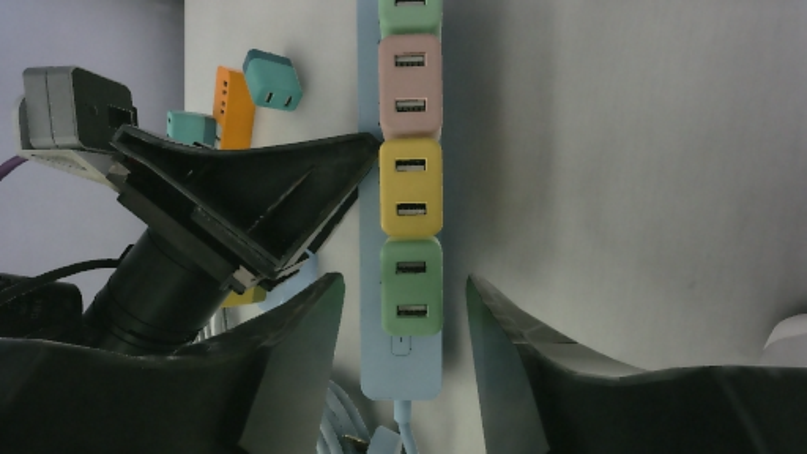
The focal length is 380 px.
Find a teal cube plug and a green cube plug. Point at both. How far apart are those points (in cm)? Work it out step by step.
Teal cube plug: pixel (265, 71), depth ≈ 33.1 cm
Green cube plug: pixel (412, 289), depth ≈ 15.8 cm
Difference across the image ≈ 20.2 cm
Depth difference = 33.1 - 15.8 = 17.3 cm
Distance = √(difference across the image² + depth difference²) = √(20.2² + 17.3²) = 26.6 cm
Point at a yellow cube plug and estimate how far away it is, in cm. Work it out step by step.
Pixel: (407, 196)
Opposite edges: (411, 139), (411, 236)
Size in pixels = 236 - 139 = 97 px
Actual size ≈ 4.0 cm
Distance = focal length × actual size / size in pixels = 380 × 4.0 / 97 = 15.7 cm
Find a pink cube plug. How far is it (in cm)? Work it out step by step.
Pixel: (420, 84)
Opposite edges: (380, 88), (441, 87)
Size in pixels = √((441 - 380)² + (88 - 87)²) = 61 px
Actual size ≈ 2.5 cm
Distance = focal length × actual size / size in pixels = 380 × 2.5 / 61 = 15.6 cm
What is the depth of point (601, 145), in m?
0.159
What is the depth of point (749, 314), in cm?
12.6
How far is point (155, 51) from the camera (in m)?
0.677
